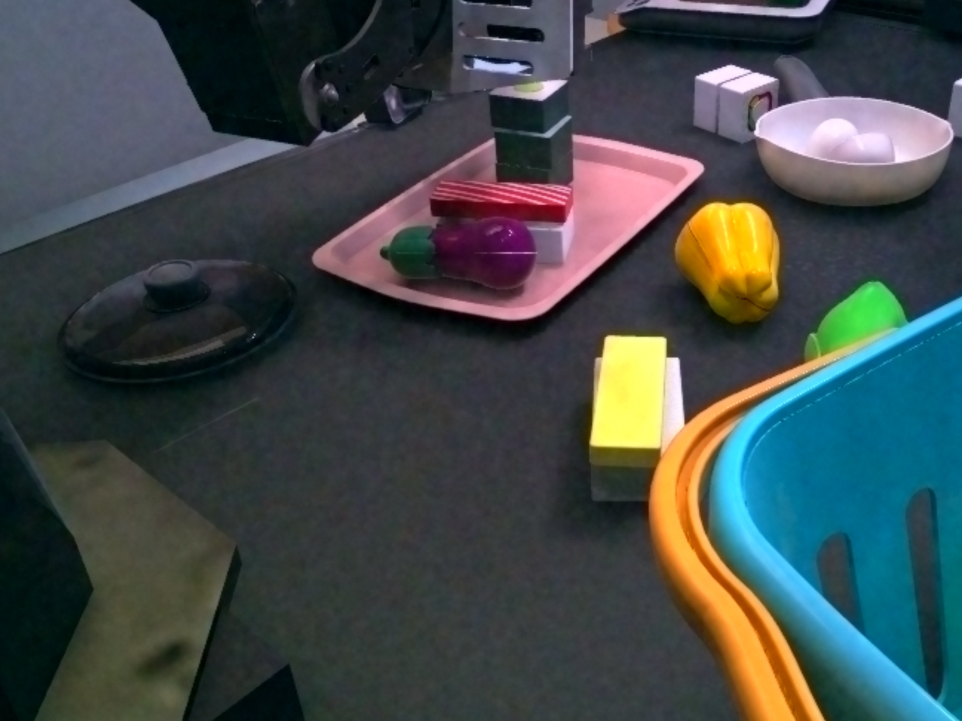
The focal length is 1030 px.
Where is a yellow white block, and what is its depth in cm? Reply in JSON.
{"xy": [634, 373], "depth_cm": 42.0}
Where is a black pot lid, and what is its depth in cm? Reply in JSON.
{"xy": [137, 333], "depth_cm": 49.8}
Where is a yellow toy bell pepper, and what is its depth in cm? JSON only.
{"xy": [729, 309], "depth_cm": 49.7}
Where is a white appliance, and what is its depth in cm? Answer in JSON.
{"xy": [699, 6], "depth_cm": 87.4}
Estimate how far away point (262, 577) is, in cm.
37.7
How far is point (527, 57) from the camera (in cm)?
47.2
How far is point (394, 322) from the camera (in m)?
0.524
